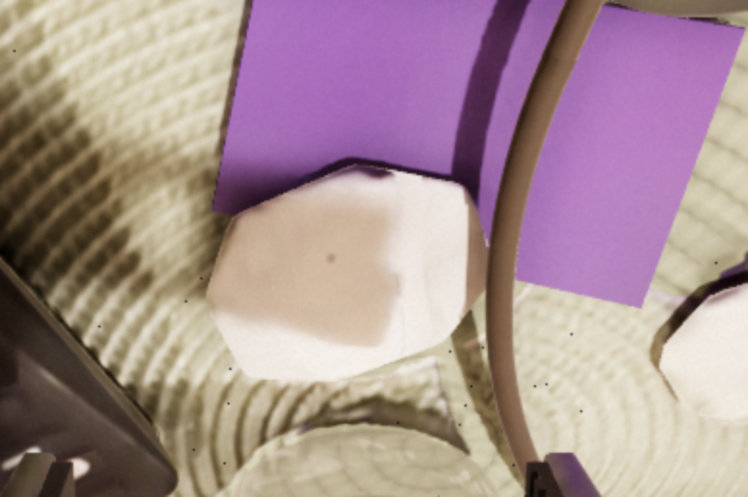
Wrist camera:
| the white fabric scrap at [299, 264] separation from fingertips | 1.8 inches |
